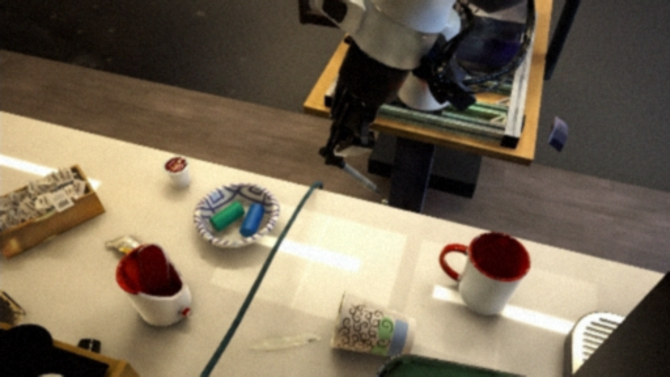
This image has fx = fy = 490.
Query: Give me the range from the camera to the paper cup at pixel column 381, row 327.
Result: 69.7 cm
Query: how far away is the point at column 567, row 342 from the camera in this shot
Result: 73.9 cm
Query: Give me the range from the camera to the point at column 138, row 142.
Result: 232.0 cm
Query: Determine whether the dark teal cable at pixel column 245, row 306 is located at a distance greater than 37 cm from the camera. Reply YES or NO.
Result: YES
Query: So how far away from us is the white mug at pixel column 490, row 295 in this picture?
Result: 73.9 cm
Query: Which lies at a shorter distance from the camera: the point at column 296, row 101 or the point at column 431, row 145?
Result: the point at column 431, row 145
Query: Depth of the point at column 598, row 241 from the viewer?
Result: 195.5 cm
